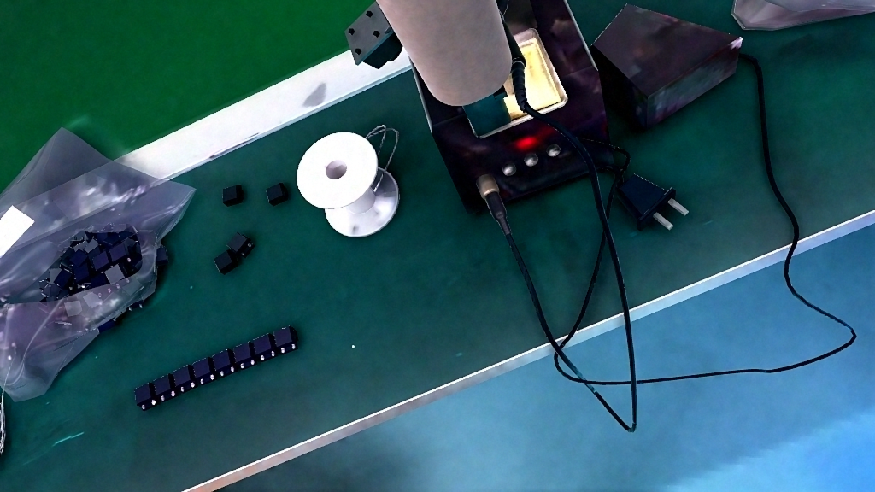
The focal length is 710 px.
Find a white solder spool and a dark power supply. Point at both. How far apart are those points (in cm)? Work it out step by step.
White solder spool: at (346, 183), depth ≈ 56.8 cm
Dark power supply: at (645, 56), depth ≈ 55.6 cm
Difference across the image ≈ 25.7 cm
Depth difference = 56.8 - 55.6 = 1.2 cm
Straight-line distance = √(difference across the image² + depth difference²) = √(25.7² + 1.2²) = 25.7 cm
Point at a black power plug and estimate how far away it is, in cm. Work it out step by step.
Pixel: (638, 190)
Edges: (634, 173), (669, 230)
Apparent span = √((669 - 634)² + (230 - 173)²) = 67 px
True span ≈ 5.2 cm
Depth = focal length × true span / apparent span = 710 × 5.2 / 67 = 55.1 cm
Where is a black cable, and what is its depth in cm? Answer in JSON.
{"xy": [795, 294], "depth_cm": 53.7}
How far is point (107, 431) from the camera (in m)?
0.609
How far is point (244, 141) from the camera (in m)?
0.685
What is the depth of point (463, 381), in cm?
55.1
